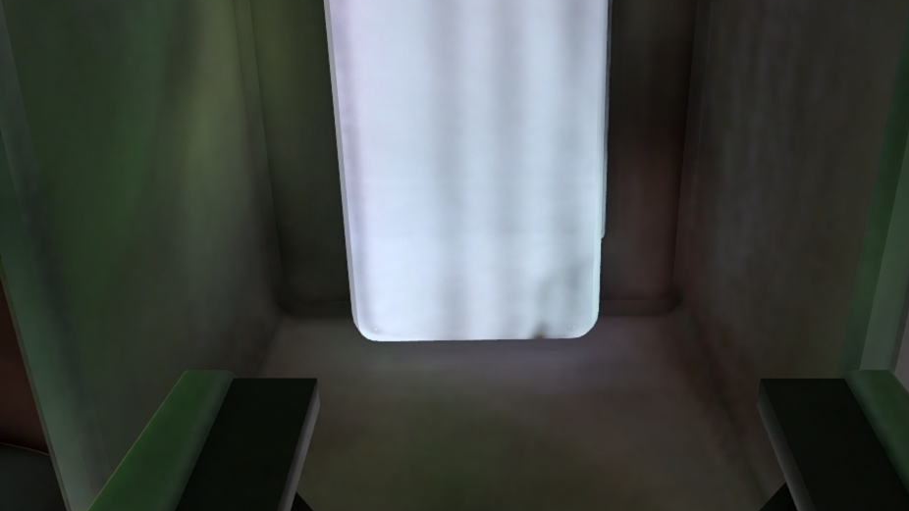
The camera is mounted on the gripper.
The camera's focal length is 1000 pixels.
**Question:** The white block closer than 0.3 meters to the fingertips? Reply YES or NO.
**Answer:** YES

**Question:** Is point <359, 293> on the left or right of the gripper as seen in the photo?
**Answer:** left

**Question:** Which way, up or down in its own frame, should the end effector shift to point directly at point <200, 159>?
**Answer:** down

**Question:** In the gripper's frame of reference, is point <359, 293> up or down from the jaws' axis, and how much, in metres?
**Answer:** down 0.061 meters

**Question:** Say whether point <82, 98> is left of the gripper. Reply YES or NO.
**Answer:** YES

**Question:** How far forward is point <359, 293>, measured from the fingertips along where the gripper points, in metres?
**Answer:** about 0.155 meters

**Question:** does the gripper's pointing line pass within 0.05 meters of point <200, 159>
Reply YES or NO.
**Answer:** NO

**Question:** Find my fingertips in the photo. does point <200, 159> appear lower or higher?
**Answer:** higher

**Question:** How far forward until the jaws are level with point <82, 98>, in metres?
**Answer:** about 0.104 meters

